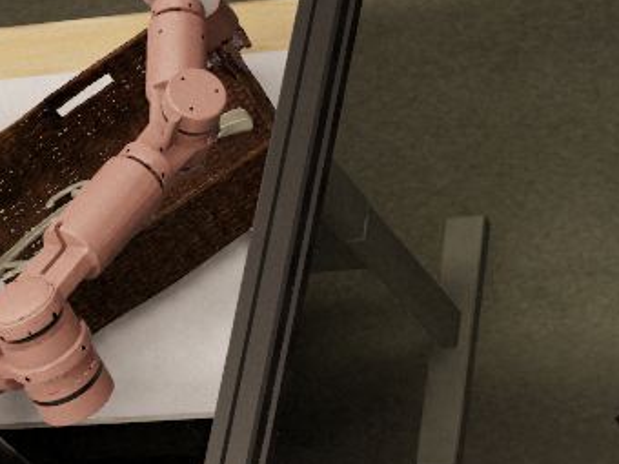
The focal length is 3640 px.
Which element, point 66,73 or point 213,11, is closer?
point 213,11

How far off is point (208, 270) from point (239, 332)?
5.406ft

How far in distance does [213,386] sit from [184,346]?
0.07m

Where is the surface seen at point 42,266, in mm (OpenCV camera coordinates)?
(-278, 36, 3787)

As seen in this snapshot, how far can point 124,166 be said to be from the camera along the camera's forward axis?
12.582ft

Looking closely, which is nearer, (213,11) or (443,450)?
(213,11)

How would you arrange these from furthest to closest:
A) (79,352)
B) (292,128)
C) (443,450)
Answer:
1. (443,450)
2. (79,352)
3. (292,128)

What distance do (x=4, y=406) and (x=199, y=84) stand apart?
783 mm

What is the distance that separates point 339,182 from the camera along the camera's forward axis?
4.69m

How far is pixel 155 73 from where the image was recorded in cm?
399.1

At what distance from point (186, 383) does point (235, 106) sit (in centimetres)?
36.1

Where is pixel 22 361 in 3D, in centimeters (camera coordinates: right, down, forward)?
(-29.5, 13.3, 375.1)

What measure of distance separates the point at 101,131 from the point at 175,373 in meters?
0.35

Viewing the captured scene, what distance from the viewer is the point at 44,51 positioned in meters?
4.77

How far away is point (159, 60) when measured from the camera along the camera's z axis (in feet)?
13.11

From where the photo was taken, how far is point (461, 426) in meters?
4.97

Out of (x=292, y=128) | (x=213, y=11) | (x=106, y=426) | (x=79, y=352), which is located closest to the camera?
(x=292, y=128)

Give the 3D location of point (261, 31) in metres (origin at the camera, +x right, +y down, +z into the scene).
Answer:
(-0.062, -0.255, 4.637)

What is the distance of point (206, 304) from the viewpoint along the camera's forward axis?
445.6 centimetres

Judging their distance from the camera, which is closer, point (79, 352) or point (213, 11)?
point (79, 352)

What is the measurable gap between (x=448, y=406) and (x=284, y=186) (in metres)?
2.13

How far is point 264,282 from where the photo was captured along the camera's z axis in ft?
9.35

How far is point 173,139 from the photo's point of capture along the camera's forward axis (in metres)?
3.88
